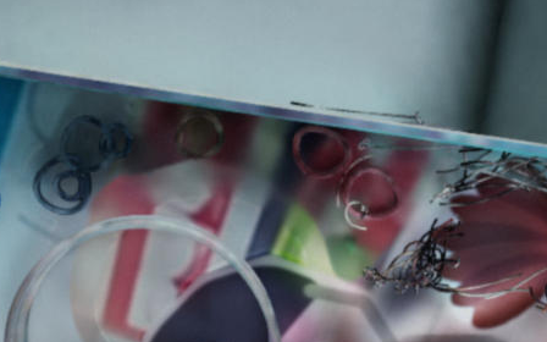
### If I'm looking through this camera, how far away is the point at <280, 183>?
about 20.3 centimeters

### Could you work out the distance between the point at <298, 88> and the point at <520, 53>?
about 6.3 centimeters

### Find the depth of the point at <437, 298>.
about 21.0 centimeters

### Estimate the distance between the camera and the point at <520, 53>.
about 17.8 centimeters

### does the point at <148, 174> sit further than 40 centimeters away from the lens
no

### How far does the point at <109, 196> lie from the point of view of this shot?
about 20.2 centimeters

